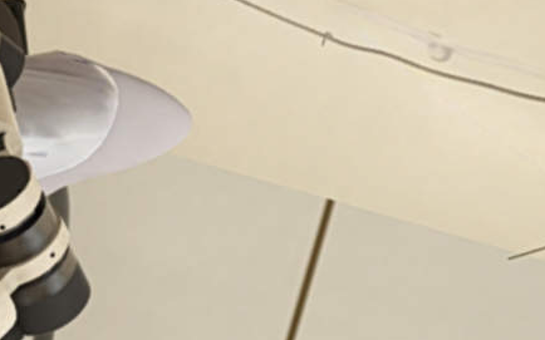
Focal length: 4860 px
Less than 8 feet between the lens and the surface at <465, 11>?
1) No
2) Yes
1)
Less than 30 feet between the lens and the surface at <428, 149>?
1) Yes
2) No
1)
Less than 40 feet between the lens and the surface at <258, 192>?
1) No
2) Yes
2)
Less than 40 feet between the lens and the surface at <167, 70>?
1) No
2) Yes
2)
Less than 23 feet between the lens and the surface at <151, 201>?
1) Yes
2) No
1)
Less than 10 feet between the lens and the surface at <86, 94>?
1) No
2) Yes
1)
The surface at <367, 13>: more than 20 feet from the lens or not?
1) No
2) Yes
1)
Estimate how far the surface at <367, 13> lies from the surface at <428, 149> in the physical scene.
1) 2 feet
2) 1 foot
2)
